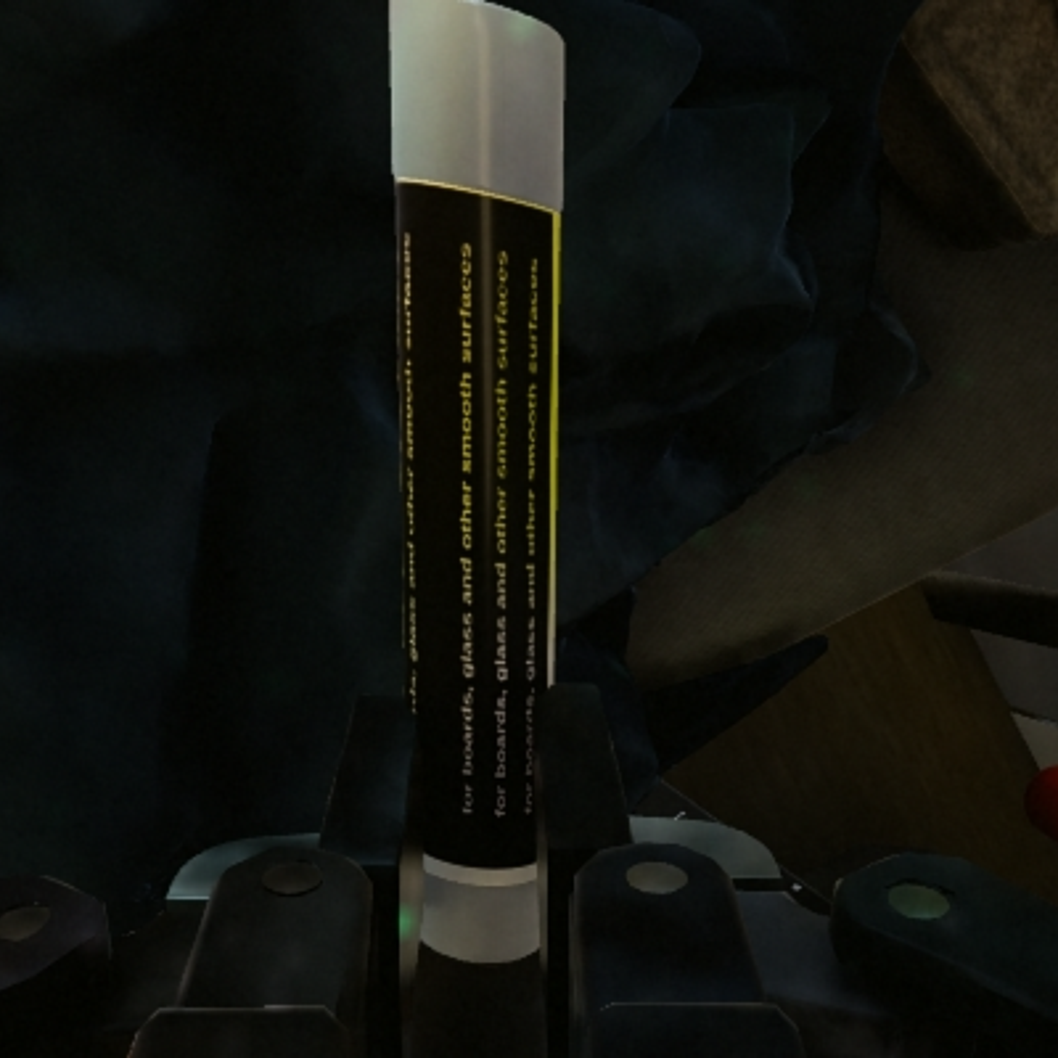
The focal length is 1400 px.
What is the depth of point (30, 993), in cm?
9.3
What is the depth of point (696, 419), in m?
0.242
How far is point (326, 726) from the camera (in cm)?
21.8
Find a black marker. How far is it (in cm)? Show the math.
Location: (480, 165)
Endpoints: (399, 481), (555, 481)
Span in pixels = 555 − 399 = 156 px
Real span ≈ 1.5 cm
Depth = focal length × real span / span in pixels = 1400 × 1.5 / 156 = 13.5 cm
